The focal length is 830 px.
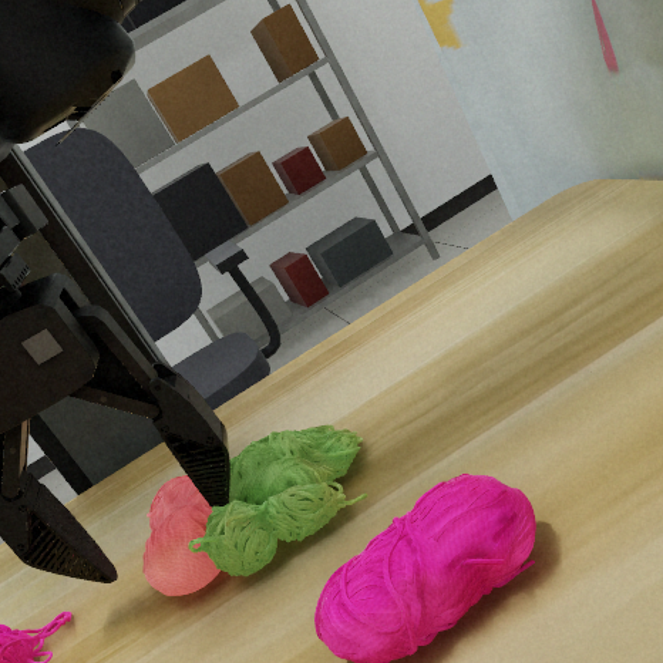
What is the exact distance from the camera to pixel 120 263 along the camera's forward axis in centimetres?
215.3

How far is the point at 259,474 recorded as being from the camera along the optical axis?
48.0 centimetres

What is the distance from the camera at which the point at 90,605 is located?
530 millimetres

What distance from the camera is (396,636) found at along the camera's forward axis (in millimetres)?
310

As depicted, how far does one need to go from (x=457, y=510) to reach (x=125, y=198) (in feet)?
6.41

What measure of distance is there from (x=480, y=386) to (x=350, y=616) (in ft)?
0.73

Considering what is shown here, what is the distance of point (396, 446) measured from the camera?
0.50 m

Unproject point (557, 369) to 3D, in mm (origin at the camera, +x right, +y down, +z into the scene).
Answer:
(131, 22, 476)

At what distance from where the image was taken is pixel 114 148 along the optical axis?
2.14 m

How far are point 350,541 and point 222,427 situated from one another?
3.95 inches

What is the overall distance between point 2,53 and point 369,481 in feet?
0.93

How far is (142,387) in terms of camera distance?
17.36 inches

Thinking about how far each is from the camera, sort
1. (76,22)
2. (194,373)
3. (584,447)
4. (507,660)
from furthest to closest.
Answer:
(194,373) > (584,447) > (76,22) > (507,660)

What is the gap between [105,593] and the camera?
1.748 ft

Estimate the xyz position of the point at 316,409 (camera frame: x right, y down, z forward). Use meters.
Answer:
(-0.011, 0.059, 0.625)

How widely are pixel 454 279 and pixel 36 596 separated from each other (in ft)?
1.36

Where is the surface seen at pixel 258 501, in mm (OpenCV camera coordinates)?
(-41, 96, 468)

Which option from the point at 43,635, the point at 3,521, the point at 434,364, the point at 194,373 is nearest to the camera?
the point at 3,521

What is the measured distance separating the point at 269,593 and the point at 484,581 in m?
0.14

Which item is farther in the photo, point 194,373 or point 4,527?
point 194,373

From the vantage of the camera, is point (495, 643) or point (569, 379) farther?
point (569, 379)

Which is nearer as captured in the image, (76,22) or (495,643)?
(495,643)

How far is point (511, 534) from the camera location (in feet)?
1.04
